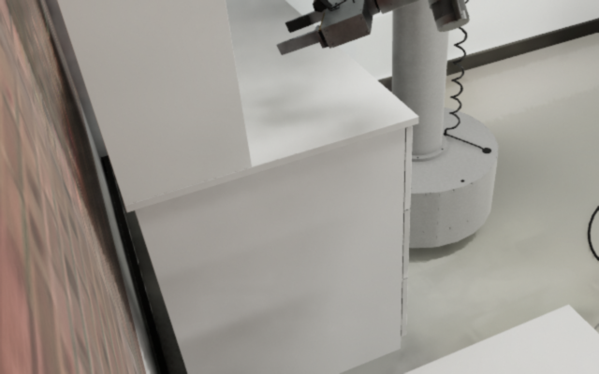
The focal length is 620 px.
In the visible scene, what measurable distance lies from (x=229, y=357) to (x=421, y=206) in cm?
73.0

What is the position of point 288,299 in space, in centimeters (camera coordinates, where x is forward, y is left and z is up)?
(142.5, 2.5, -26.1)

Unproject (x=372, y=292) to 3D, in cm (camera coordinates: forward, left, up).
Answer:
(152.8, -18.2, -26.1)

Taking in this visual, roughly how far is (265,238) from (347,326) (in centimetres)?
41.6

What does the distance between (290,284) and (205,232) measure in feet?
0.908

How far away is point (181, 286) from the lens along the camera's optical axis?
1.276m

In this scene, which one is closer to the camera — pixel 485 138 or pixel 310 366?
pixel 310 366

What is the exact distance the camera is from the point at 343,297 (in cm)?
149.6

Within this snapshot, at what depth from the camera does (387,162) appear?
1.305 metres

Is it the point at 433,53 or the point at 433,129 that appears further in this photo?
the point at 433,129

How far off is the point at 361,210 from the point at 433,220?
22.45 inches

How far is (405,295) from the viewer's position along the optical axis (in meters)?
1.588

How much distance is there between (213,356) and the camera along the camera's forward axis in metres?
1.434

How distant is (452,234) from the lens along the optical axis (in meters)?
1.910

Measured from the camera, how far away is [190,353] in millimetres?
1399

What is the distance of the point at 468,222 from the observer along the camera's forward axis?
1.912 m

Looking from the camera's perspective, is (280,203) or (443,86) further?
(443,86)
